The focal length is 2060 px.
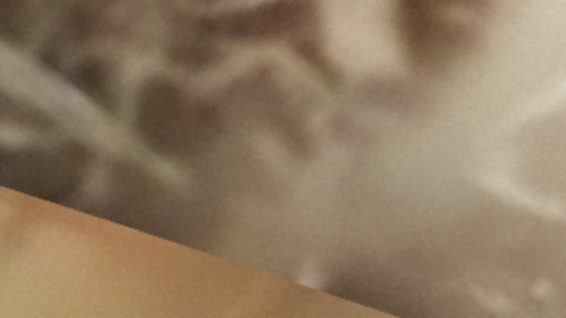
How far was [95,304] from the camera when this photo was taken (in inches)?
12.28

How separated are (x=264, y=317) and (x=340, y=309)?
1.2 cm

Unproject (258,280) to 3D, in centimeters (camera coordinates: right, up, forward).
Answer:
(-0.4, -1.9, 31.6)

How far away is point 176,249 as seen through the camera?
317 mm

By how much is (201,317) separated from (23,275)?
28mm

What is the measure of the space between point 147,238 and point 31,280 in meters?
0.02

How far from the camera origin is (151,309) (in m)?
0.31

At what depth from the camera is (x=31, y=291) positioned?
0.31m

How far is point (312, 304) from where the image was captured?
0.32 meters

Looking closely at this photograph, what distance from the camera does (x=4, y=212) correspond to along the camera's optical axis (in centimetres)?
31.7

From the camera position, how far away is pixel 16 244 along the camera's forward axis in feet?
1.03

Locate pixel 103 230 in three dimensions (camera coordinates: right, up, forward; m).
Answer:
(-0.028, -0.011, 0.317)

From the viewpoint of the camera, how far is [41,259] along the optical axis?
1.031 ft

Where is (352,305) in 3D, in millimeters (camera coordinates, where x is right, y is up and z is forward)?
(11, -23, 316)

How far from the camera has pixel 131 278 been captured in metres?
0.31
